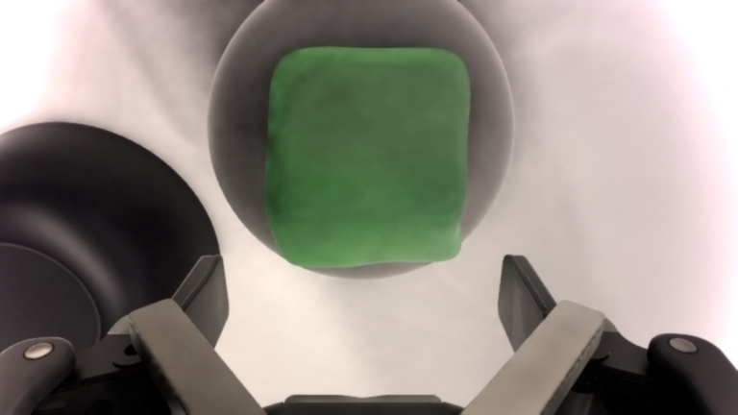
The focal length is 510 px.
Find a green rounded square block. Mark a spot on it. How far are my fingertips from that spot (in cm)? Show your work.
Where the fingertips would meet: at (365, 261), depth ≈ 17.2 cm
Green rounded square block: at (385, 149), depth ≈ 18.6 cm
Ahead = object depth - fingertip depth = 18.6 - 17.2 = 1.4 cm
Right of the fingertips ≈ 0.7 cm
Down from the fingertips ≈ -3.9 cm
Straight-line distance = √(ahead² + right² + down²) = √(1.4² + 0.7² + (-3.9)²) = 4.2 cm
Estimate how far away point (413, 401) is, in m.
0.098
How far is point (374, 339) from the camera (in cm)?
35.1
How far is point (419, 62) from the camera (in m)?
0.197
